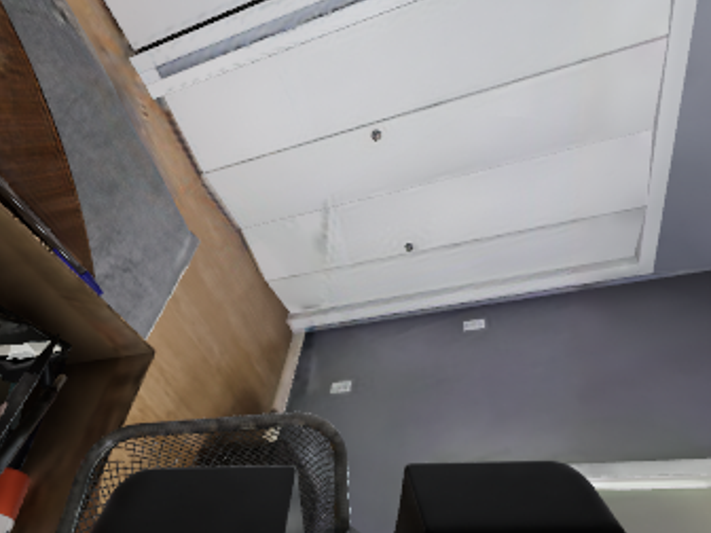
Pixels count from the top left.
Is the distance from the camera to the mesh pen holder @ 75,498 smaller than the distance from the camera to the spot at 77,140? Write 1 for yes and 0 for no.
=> 1
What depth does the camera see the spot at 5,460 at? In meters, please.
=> 0.229 meters
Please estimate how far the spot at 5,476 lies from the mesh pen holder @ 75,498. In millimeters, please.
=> 129 millimeters
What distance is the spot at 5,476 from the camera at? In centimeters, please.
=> 22.8 centimeters
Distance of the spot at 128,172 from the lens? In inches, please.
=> 47.7 inches
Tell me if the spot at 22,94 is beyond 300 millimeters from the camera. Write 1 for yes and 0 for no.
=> 1
